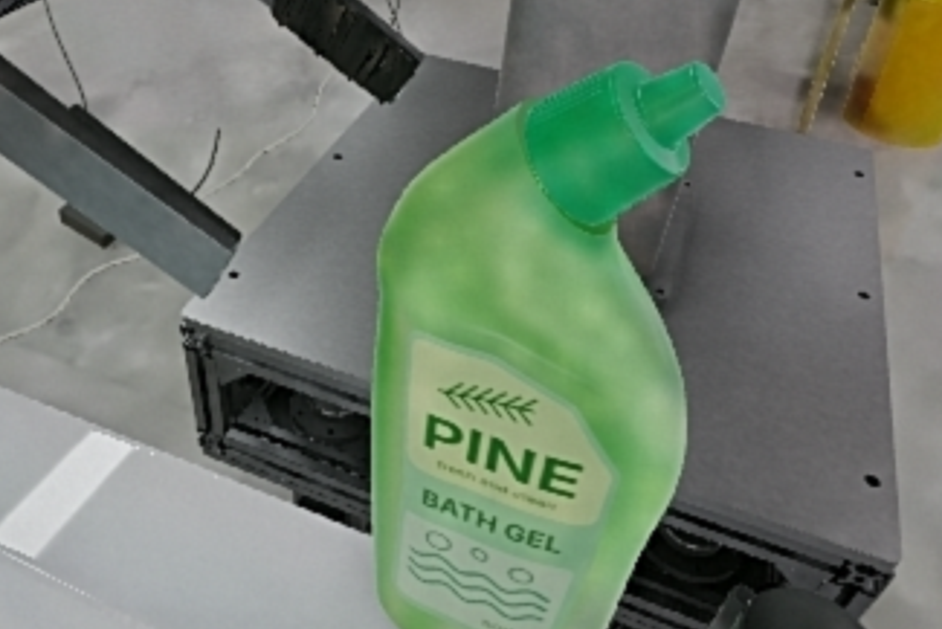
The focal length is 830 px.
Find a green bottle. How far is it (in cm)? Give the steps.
Pixel: (549, 468)
Edge pixels: (371, 392), (683, 392)
Size in pixels = 683 - 371 = 312 px
Real size ≈ 9.0 cm
Distance from the camera = focal length * real size / size in pixels = 830 * 9.0 / 312 = 23.9 cm
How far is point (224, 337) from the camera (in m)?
0.638
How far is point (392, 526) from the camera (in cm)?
28.4
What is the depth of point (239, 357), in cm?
65.5
